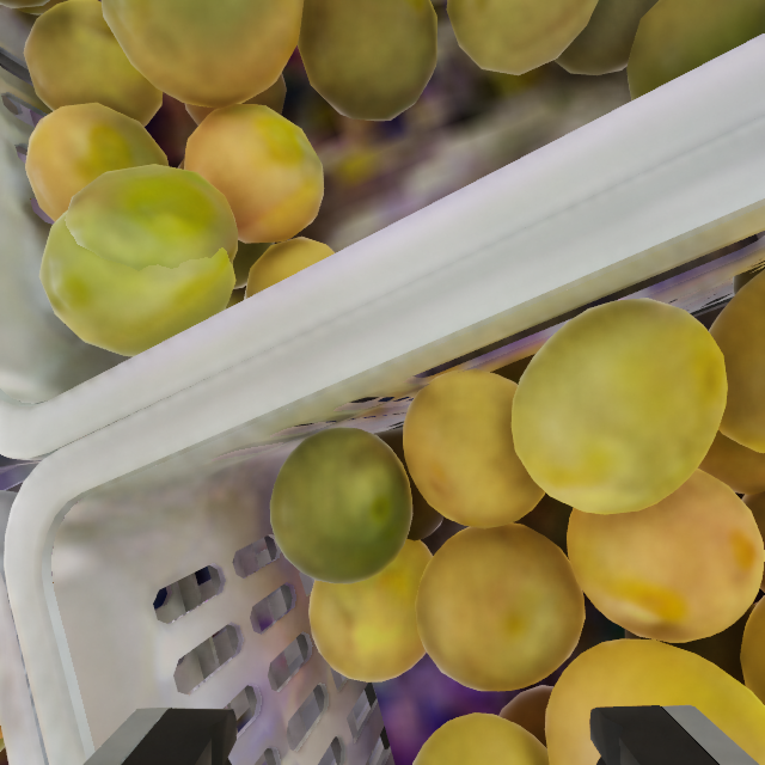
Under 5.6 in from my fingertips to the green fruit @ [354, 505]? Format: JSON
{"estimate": true}
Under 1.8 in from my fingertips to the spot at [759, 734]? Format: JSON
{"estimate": false}
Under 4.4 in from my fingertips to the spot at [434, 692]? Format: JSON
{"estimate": false}
